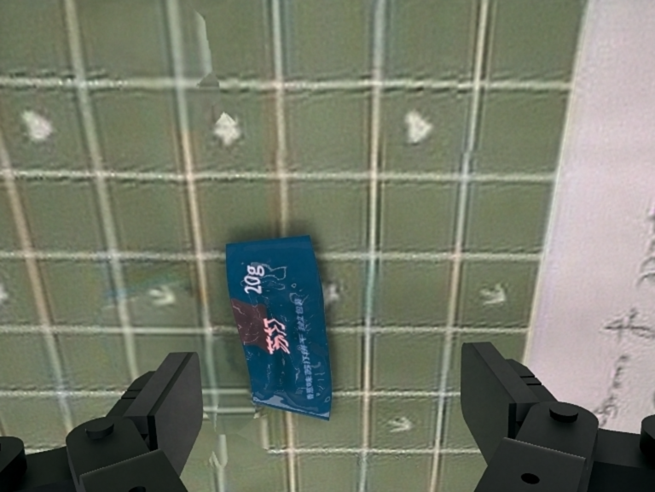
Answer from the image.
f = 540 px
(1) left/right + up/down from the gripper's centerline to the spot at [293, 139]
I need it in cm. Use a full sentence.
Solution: In its own frame, the gripper should go toward the spot at [293, 139] by 1.8 centimeters left and 6.5 centimeters up.
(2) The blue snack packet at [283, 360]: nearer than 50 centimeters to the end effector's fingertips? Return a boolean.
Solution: true
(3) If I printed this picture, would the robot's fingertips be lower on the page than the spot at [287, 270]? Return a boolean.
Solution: True.
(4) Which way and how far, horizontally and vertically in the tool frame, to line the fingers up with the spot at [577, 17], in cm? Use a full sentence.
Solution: It's 12.2 centimeters right and 12.3 centimeters up in the gripper's frame.
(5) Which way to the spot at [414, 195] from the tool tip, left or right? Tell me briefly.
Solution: The spot at [414, 195] lies to the gripper's right.
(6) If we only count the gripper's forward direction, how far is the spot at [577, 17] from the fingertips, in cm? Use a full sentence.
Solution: The approach depth from the fingertips to the spot at [577, 17] is about 13.8 centimeters.
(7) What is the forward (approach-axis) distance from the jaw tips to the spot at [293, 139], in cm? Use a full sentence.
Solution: To be level with the spot at [293, 139], the gripper must still advance 15.1 centimeters.
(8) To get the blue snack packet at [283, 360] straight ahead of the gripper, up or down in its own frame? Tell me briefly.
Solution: You'd move down.
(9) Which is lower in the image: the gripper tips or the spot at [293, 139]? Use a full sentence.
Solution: The gripper tips are lower in the image.
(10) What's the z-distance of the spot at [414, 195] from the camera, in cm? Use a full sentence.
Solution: Relative to the camera, the spot at [414, 195] sits at a depth of 29.8 centimeters.
